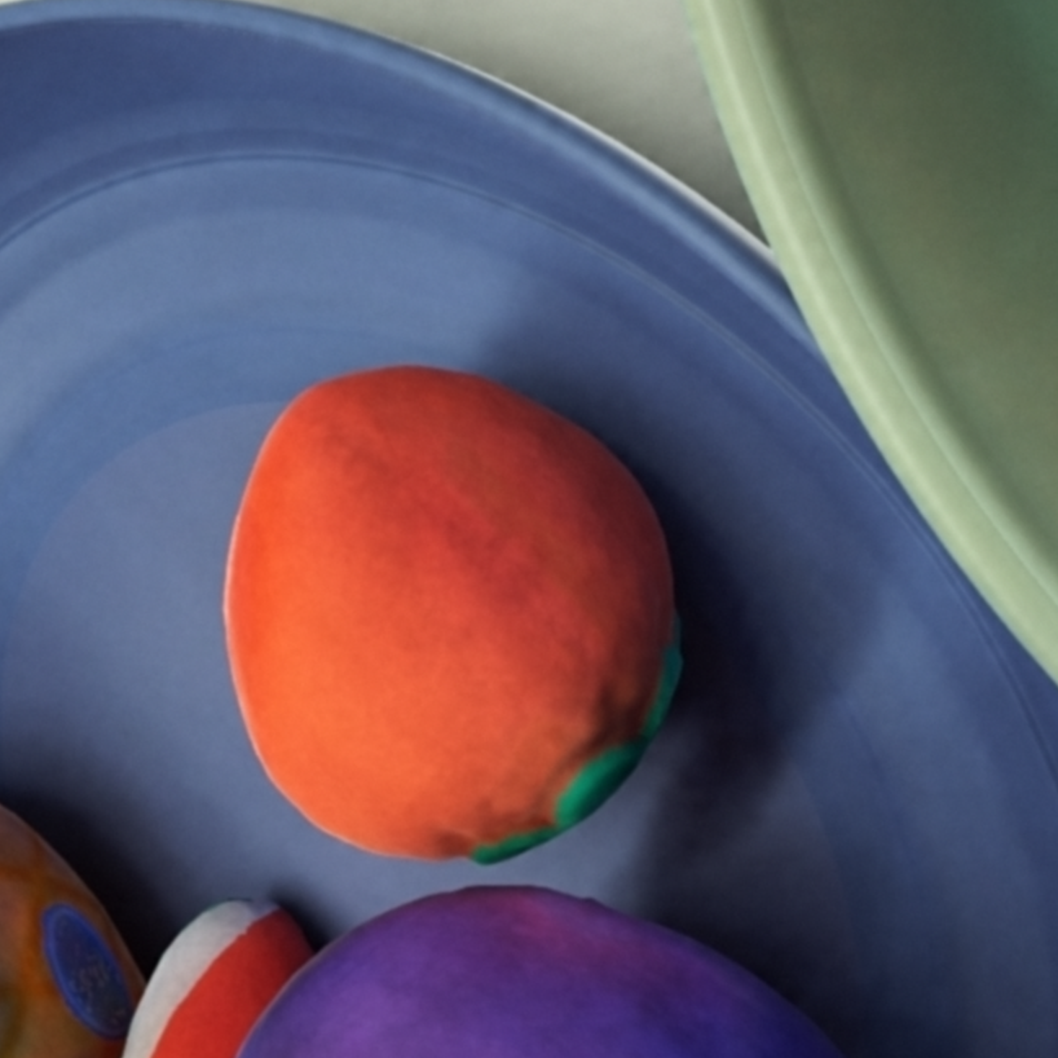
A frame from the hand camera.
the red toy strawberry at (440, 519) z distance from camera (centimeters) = 15.9
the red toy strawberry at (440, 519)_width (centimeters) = 4.7
